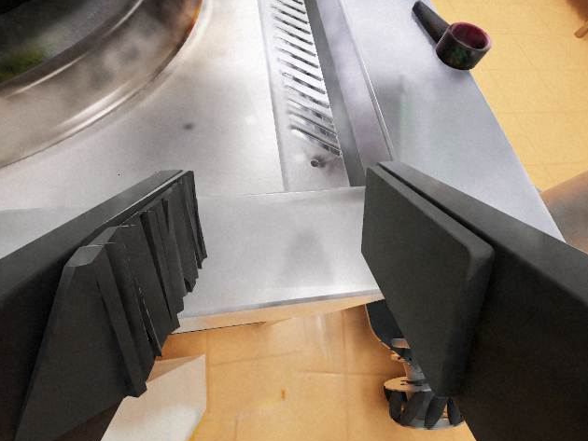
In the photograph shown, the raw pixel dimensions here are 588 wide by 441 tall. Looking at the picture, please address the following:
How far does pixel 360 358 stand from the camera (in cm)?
86.1

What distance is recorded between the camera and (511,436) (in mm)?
35

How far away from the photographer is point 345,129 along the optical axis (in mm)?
204

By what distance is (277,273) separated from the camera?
4.51 inches

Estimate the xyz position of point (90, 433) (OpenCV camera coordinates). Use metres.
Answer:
(-0.028, 0.030, 0.039)

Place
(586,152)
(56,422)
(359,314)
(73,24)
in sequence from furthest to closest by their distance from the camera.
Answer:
1. (586,152)
2. (359,314)
3. (73,24)
4. (56,422)

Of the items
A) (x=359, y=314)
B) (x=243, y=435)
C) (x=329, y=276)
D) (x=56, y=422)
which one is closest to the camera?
(x=56, y=422)

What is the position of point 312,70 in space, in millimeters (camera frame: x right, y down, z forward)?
(14, -120, 216)

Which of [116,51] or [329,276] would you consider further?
[116,51]

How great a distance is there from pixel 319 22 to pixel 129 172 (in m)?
0.207

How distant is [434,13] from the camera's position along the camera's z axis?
188 mm

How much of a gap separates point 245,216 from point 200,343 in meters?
0.810

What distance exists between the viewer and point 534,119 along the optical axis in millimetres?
1367

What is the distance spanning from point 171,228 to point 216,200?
0.064 metres

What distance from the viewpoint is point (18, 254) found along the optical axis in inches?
1.35

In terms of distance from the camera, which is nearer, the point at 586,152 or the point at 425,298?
the point at 425,298

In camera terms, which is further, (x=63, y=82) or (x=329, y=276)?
(x=63, y=82)

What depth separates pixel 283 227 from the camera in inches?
4.82

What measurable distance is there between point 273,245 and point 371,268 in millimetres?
51

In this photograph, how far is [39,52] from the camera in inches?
6.64

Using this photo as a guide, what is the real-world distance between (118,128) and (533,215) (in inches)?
9.51

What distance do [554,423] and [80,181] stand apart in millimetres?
201

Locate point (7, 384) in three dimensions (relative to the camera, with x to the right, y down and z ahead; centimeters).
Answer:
(-2.9, 1.6, 2.7)
